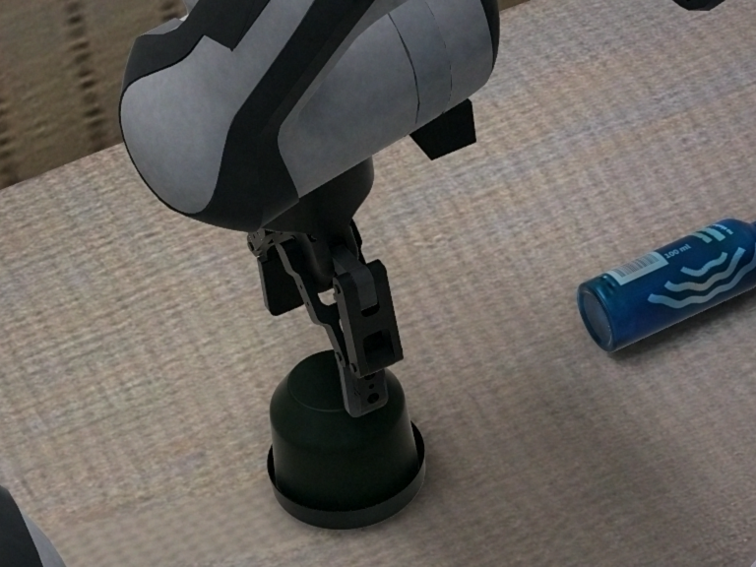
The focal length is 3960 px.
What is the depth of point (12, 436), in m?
2.13
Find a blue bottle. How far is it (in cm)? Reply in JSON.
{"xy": [740, 247], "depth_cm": 213.2}
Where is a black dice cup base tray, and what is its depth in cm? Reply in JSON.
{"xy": [356, 519], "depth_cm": 204.6}
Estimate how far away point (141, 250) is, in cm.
223.9
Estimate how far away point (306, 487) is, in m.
2.04
